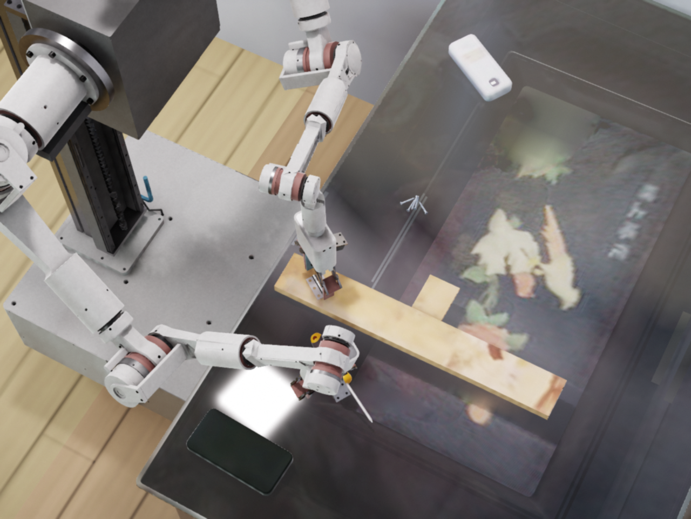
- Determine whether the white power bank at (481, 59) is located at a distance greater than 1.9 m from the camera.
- yes
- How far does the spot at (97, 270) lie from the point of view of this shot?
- 2.87 m
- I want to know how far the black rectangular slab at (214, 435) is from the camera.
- 2.20 m
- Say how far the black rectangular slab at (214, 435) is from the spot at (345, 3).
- 1.44 m
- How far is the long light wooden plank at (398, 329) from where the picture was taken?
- 2.29 m
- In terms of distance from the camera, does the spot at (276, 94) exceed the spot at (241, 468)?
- yes
